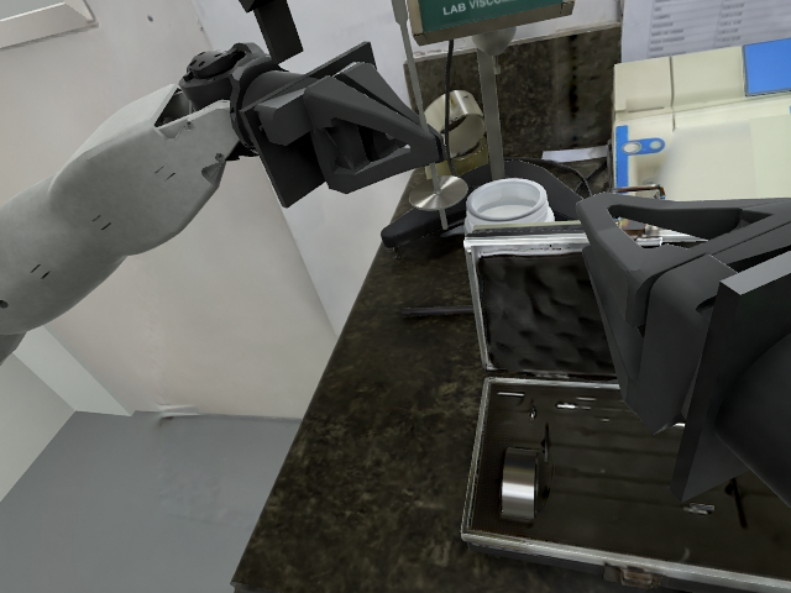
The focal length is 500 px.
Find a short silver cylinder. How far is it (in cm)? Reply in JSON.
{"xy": [520, 462], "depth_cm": 33.1}
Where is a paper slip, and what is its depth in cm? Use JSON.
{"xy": [580, 155], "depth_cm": 70.9}
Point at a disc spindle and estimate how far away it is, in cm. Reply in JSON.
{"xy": [446, 195], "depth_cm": 27.9}
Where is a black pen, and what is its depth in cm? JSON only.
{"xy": [427, 311], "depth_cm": 53.2}
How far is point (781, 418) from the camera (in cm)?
12.7
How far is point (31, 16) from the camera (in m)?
0.85
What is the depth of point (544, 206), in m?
0.46
